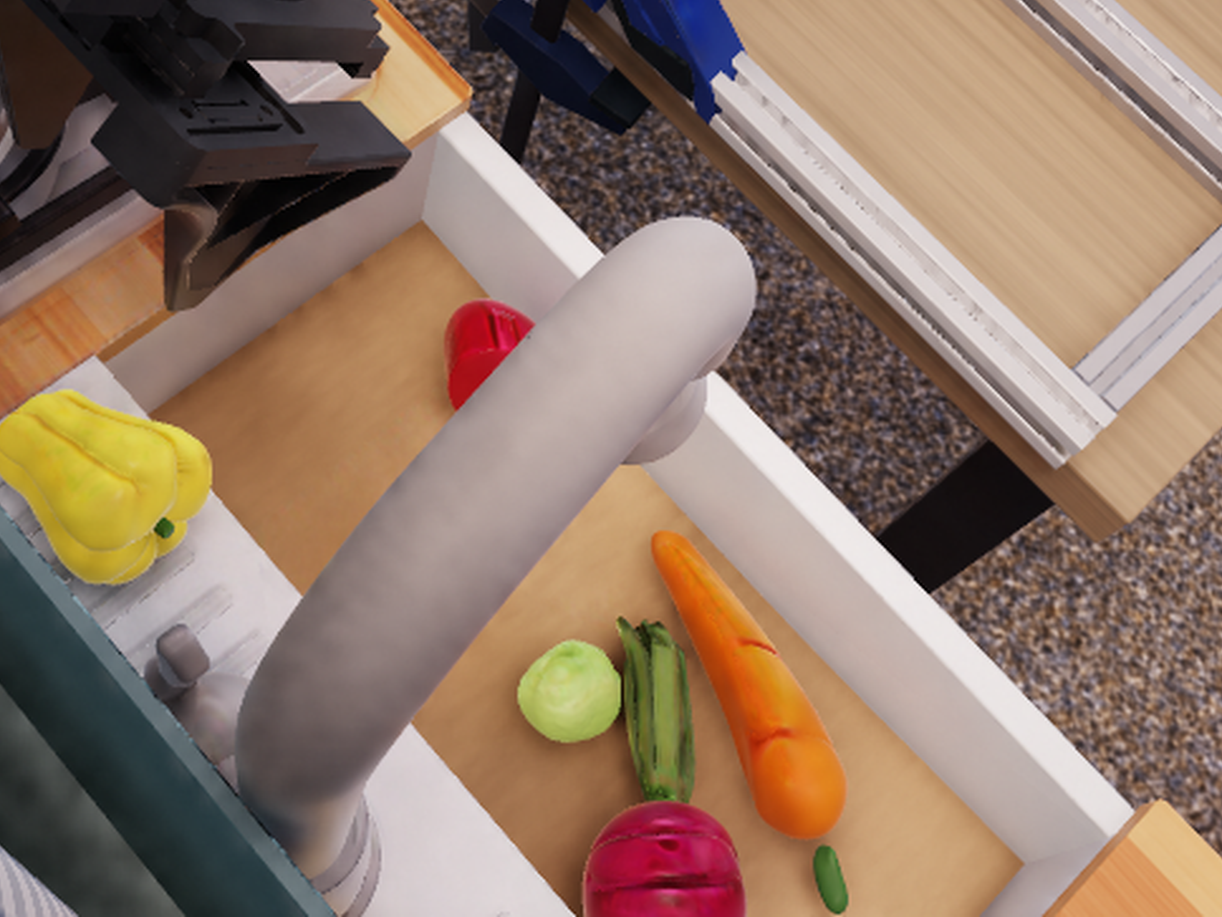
Does the light green vegetable @ 556,683 measure less than 80 mm from side to side?
[1] No
[2] Yes
[2] Yes

How wide should I open the fingers to get around the yellow bell pepper @ 124,506?
[1] 46 mm
[2] 28 mm
[1] 46 mm

depth check: the orange carrot @ 741,653 vs the yellow bell pepper @ 124,506, which is farther
[1] the yellow bell pepper
[2] the orange carrot
[2] the orange carrot

What would a ruler say the orange carrot @ 741,653 is, lengthwise?
[1] 219 mm
[2] 104 mm
[2] 104 mm

Checking: how far is the dark pink beet @ 690,867 from my camera right now?
[1] 506 mm
[2] 830 mm
[1] 506 mm

